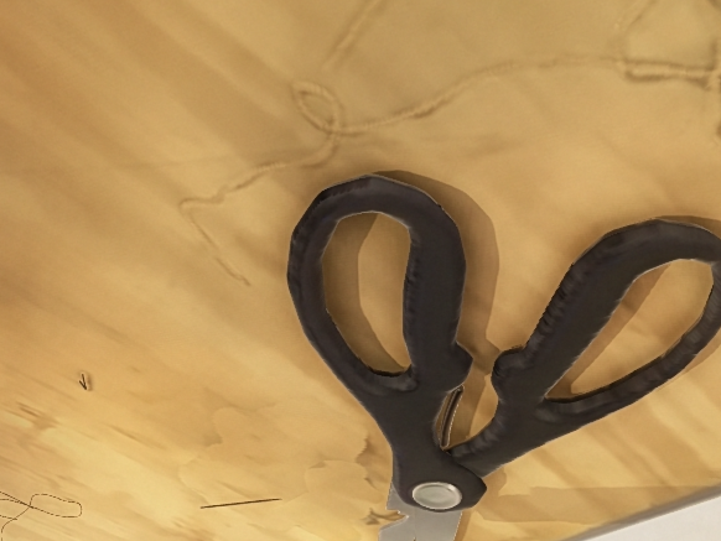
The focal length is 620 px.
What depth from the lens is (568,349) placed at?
153 millimetres

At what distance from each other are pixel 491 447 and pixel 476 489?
0.03 m

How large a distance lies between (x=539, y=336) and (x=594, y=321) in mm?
14

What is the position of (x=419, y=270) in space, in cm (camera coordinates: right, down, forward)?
(1.4, 0.0, 14.3)

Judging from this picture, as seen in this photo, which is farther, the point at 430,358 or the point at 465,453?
the point at 465,453

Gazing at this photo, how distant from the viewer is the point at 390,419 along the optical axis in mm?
181

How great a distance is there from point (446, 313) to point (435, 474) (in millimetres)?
73

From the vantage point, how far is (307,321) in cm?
15.8

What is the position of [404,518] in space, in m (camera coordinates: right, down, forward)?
(0.016, 0.092, 0.231)

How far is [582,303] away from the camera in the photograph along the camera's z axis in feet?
0.47

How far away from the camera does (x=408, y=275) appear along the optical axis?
147 millimetres

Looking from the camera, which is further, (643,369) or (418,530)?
(418,530)

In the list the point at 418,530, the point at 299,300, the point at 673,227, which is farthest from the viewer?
the point at 418,530

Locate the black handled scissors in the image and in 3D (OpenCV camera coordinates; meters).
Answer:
[428, 316], at (0.016, 0.011, 0.151)

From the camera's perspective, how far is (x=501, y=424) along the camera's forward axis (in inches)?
6.97

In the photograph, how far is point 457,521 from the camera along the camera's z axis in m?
0.22

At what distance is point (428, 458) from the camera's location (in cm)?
19.3

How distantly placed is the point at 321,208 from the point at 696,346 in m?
0.10
